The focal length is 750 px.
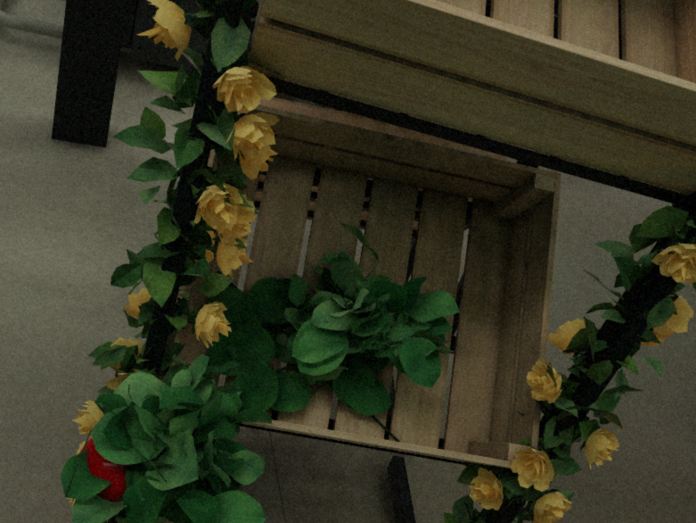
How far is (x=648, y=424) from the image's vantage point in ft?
5.673

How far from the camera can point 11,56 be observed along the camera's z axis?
2.280 metres

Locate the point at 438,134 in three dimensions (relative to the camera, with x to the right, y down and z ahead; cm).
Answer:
(8.2, -11.4, 67.5)

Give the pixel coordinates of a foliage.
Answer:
[139, 420]

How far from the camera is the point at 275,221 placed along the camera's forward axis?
3.304ft

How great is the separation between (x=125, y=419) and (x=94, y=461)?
5.1 centimetres

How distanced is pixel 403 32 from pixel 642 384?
153.8cm

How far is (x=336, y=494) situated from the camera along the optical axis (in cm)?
128.3

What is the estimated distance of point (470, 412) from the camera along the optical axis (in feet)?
3.301

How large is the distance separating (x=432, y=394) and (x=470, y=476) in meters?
0.118

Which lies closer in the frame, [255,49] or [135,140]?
[255,49]

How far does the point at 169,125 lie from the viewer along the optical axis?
7.301ft

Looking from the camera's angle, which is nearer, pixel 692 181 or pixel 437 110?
pixel 437 110

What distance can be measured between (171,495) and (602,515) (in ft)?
3.413

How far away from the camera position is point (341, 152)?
3.228 feet

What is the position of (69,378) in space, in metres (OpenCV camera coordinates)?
(-0.490, 0.206, 1.306)

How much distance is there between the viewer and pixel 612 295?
2.193 m

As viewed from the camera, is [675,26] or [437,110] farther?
[675,26]
